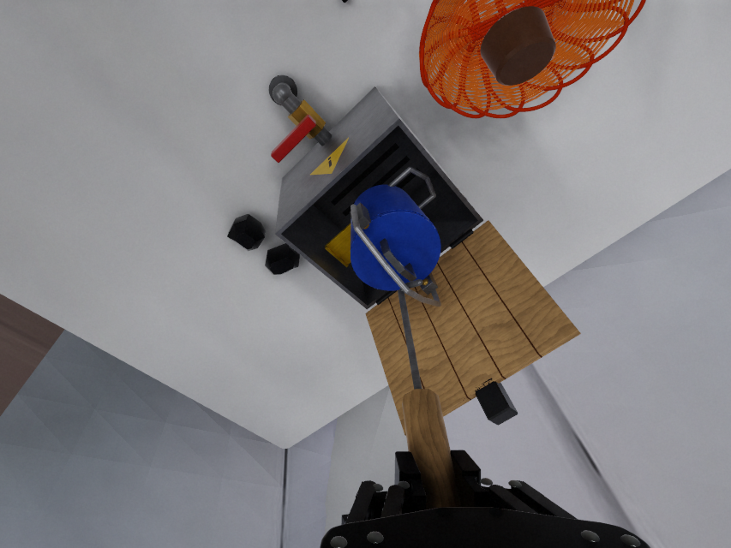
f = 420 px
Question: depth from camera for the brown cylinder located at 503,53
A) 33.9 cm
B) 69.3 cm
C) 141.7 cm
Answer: A) 33.9 cm

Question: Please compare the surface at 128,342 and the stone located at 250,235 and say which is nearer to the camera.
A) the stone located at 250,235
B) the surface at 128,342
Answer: A) the stone located at 250,235

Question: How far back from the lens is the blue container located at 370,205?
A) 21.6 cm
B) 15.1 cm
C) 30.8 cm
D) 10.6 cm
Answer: C) 30.8 cm

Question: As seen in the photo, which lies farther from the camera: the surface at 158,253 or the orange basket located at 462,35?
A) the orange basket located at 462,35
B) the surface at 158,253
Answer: B) the surface at 158,253

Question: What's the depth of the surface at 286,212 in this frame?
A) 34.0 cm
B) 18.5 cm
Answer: A) 34.0 cm

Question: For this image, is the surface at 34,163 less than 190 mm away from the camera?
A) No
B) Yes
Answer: A) No

